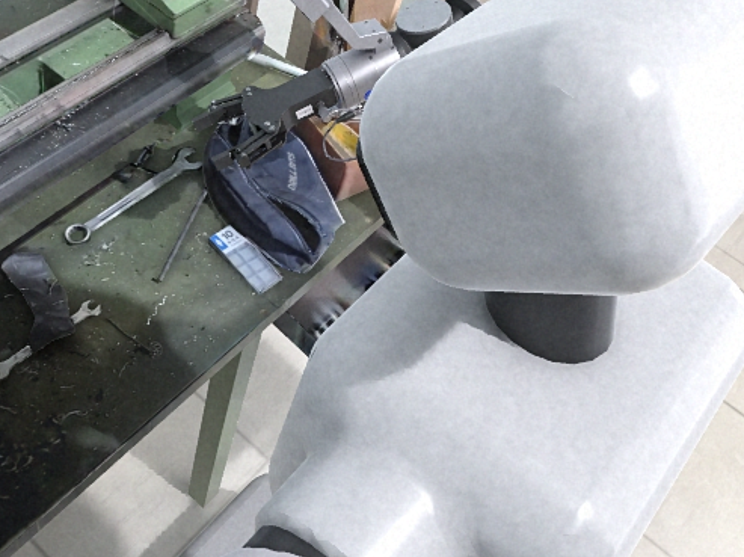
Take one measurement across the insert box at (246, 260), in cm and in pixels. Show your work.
Real size ≈ 9.9 cm
Edge pixels: (218, 232), (273, 286)
Apparent size = √((273 - 218)² + (286 - 232)²) = 77 px
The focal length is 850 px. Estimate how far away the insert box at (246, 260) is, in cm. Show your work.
Depth = focal length × real size / apparent size = 850 × 9.9 / 77 = 109.3 cm
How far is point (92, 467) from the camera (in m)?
0.877
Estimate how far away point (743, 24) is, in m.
0.328
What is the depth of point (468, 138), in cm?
33.6
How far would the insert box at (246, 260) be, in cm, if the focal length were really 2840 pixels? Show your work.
Depth = focal length × real size / apparent size = 2840 × 9.9 / 77 = 365.1 cm
